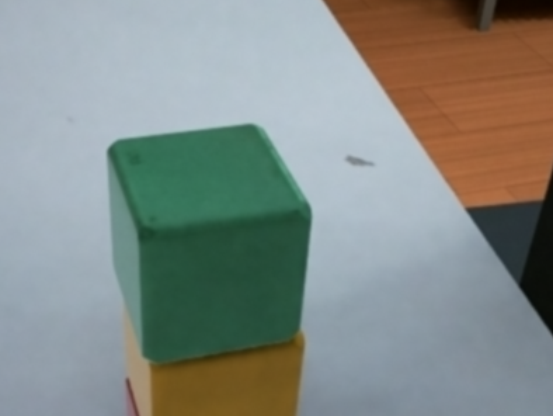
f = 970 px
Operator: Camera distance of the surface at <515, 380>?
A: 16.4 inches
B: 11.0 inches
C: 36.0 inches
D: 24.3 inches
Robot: A
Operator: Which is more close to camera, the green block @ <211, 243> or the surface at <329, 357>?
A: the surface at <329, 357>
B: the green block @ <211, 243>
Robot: B
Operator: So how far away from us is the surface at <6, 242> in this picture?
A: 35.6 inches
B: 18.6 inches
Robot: B
